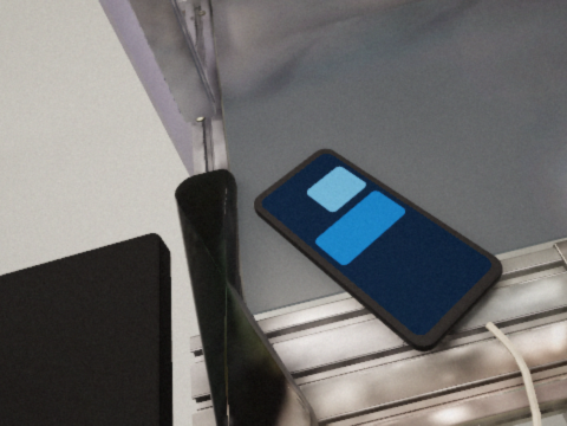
Question: Compute the depth of the spot at (93, 413) in camera coordinates.
(A) 86mm
(B) 606mm
(C) 165mm
(D) 316mm
Answer: (D) 316mm

Question: Hey, which is nearer the camera, the spot at (115, 420) or the spot at (280, 406)?
(A) the spot at (115, 420)
(B) the spot at (280, 406)
Answer: (B) the spot at (280, 406)

Question: Let me know the depth of the phone near (379, 262).
(A) 465mm
(B) 317mm
(C) 684mm
(D) 215mm
Answer: (B) 317mm

Question: Need the closer of the spot at (412, 206) and the spot at (155, 40) to the camera.
(A) the spot at (155, 40)
(B) the spot at (412, 206)
Answer: (B) the spot at (412, 206)

Question: What's the depth to the spot at (325, 349)?
(A) 1092mm
(B) 160mm
(C) 303mm
(D) 575mm
Answer: (C) 303mm

